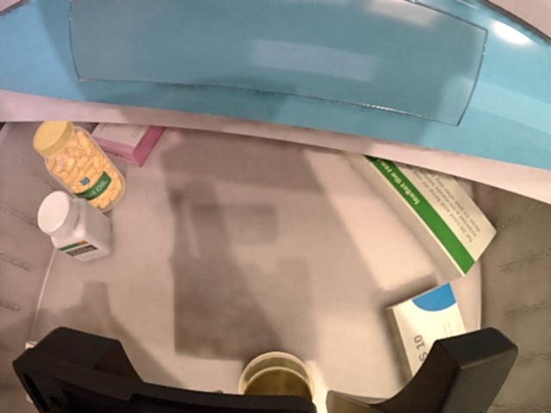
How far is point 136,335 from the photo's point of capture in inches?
6.94

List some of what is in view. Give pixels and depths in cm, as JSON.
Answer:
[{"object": "white pill bottle", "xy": [76, 243], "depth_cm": 16.7}]

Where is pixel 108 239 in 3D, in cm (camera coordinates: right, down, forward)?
(-13.8, 2.7, 20.1)

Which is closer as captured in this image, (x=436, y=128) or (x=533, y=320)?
(x=436, y=128)

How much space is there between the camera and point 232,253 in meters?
0.206

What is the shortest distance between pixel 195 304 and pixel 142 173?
0.129 meters

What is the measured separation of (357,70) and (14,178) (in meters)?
0.248

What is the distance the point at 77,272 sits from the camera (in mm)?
194

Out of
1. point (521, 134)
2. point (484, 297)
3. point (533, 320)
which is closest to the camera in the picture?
point (521, 134)

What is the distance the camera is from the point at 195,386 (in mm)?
163

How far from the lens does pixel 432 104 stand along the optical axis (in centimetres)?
6.3

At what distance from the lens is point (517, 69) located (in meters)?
0.050

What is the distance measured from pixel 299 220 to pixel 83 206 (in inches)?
6.62

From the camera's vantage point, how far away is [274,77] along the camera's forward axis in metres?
0.067

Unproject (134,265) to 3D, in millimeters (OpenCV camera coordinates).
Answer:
(-113, 47, 200)

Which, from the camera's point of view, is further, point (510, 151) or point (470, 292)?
point (470, 292)

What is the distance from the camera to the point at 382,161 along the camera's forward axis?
0.719 ft

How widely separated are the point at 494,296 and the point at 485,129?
19.2cm
